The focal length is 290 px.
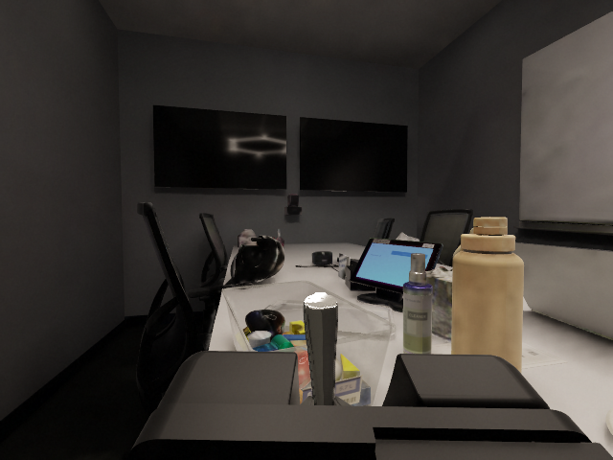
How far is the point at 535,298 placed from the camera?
30.30 inches

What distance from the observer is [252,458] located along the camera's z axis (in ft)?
0.130

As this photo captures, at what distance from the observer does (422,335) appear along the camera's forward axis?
1.680 ft

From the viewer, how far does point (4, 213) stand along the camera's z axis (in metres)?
1.374

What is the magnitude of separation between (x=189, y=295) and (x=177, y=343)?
380 millimetres

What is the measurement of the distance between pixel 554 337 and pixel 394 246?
434 mm

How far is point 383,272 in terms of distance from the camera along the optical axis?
0.895 meters

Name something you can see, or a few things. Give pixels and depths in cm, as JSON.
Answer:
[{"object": "spray bottle", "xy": [420, 296], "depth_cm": 50.9}, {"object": "chair", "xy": [169, 344], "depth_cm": 107.7}, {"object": "white cylinder", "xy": [257, 335], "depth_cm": 52.9}, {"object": "metal utensil", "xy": [313, 310], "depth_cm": 16.3}, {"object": "black backpack", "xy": [263, 260], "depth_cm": 113.9}]

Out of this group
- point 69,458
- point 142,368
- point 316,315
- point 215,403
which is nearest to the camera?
point 215,403

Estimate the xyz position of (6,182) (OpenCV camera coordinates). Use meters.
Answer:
(-1.433, -0.226, 1.387)

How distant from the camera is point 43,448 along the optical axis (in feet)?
4.278

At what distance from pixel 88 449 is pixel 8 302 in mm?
787

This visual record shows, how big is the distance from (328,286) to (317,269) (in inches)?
14.46

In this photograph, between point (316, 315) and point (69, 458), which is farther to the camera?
point (69, 458)

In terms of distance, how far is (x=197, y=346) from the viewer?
4.037 feet

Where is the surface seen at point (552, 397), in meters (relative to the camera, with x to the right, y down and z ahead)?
(0.356, 0.243, 0.422)

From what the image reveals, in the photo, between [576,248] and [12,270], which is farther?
[12,270]

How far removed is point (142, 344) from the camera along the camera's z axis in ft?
3.365
